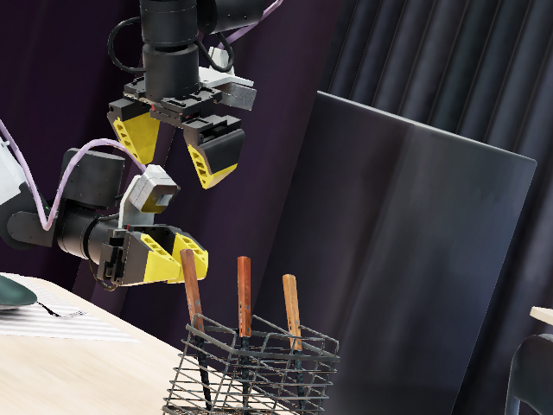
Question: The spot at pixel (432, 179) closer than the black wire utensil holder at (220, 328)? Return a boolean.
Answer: False

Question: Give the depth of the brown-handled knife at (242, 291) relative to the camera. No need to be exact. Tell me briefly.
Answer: The brown-handled knife at (242, 291) sits about 1.6 metres away.

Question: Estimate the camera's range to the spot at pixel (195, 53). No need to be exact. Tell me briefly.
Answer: That's 1.4 metres.

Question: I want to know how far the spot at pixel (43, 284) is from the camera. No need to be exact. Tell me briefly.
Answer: 2.2 metres.

